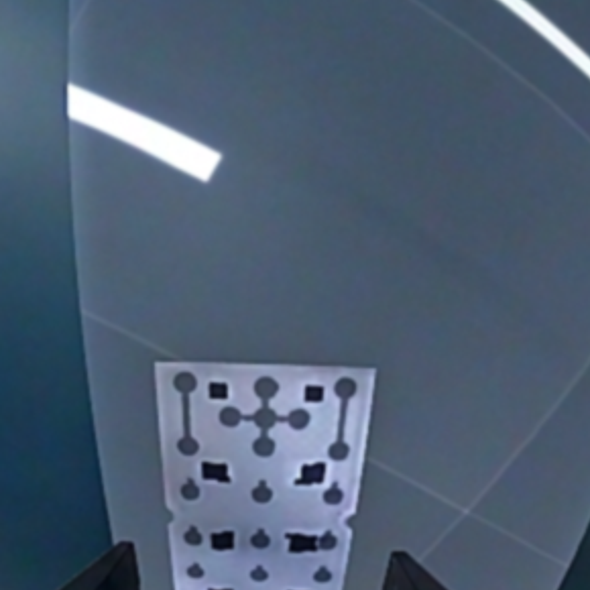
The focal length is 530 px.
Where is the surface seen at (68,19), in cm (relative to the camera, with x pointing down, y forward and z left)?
(-5.6, 8.8, 4.1)

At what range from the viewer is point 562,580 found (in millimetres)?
129

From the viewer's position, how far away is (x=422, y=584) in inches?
3.16

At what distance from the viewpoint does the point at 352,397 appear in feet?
0.347

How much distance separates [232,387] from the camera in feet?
0.341

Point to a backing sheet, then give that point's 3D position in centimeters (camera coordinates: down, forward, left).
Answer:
[552, 175], at (-2.6, 9.6, -5.0)

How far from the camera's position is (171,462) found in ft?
0.355

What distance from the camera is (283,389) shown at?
0.105 meters

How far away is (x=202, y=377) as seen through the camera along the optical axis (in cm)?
10.3

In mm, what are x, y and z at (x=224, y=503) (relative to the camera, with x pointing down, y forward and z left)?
(47, 111, 16)

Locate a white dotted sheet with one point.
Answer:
(257, 552)

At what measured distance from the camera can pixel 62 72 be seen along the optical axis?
9.0 cm
